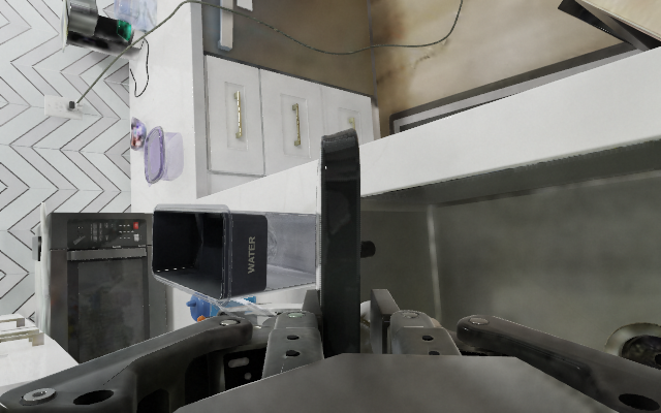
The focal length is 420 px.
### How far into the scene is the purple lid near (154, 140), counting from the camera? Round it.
1.3 m.

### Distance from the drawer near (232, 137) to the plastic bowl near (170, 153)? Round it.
0.2 m.

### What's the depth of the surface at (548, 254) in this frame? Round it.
0.7 m.

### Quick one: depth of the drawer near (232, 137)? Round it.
1.3 m.

